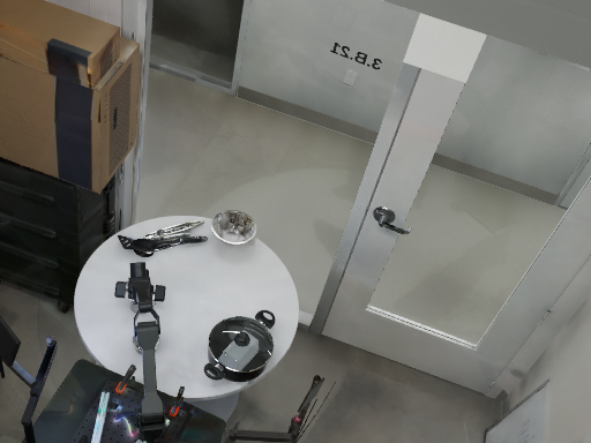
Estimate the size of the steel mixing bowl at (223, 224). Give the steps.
Physical size ≈ 19.2 cm
Opposite edges: (212, 228), (255, 228)
Size in the image = 255 - 212 = 43 px
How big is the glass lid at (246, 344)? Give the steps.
Physical size ≈ 24.4 cm
Opposite edges: (209, 344), (273, 344)
Size in the image = 273 - 209 = 64 px
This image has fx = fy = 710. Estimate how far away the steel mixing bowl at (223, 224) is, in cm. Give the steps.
Depth = focal length × physical size / size in the image = 710 × 19.2 / 43 = 317.0 cm
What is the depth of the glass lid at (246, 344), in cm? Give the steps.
Depth = focal length × physical size / size in the image = 710 × 24.4 / 64 = 270.7 cm
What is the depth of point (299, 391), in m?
3.55
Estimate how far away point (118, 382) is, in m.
2.51
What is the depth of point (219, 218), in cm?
317.2
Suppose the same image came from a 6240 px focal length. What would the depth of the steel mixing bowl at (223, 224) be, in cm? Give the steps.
Depth = focal length × physical size / size in the image = 6240 × 19.2 / 43 = 2786.2 cm
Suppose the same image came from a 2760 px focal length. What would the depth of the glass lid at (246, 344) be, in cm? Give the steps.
Depth = focal length × physical size / size in the image = 2760 × 24.4 / 64 = 1052.2 cm
